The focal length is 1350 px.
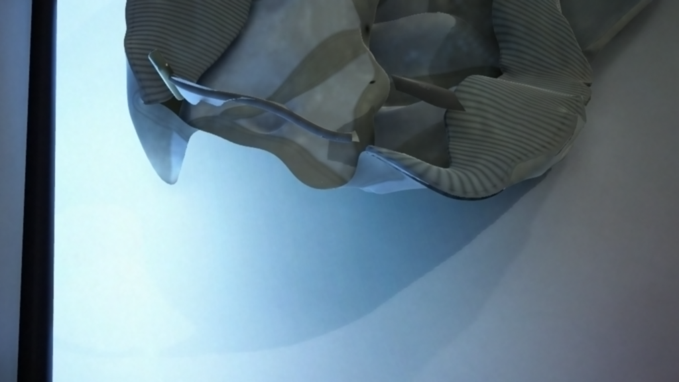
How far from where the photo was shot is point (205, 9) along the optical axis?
1.580ft

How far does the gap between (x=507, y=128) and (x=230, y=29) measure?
111mm

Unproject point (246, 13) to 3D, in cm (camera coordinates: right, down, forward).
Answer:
(-3.4, -6.4, 49.1)

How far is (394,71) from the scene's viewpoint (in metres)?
0.516

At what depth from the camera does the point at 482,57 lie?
1.679ft

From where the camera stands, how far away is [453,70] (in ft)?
1.679

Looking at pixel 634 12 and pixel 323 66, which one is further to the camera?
pixel 634 12

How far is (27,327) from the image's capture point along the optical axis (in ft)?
1.184

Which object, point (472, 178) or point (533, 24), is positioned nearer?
point (472, 178)

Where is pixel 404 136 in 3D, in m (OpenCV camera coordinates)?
(0.023, -0.019, 0.476)

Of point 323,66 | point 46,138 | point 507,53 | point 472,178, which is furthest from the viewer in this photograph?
point 507,53

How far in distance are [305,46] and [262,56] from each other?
15 millimetres

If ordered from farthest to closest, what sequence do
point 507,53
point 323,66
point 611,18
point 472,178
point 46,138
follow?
point 611,18 → point 507,53 → point 323,66 → point 46,138 → point 472,178

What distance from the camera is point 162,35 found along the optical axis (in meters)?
0.469

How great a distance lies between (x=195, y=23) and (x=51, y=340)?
0.491 feet

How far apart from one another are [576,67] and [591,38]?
30mm

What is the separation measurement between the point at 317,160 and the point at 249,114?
0.043m

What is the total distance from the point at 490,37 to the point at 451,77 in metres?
0.030

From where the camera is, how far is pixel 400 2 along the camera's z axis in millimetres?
547

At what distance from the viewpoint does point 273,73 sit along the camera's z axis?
0.463 meters

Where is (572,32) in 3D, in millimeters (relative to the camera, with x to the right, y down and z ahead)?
(85, -58, 497)

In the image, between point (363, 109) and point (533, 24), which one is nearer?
point (363, 109)

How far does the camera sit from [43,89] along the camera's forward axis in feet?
1.472
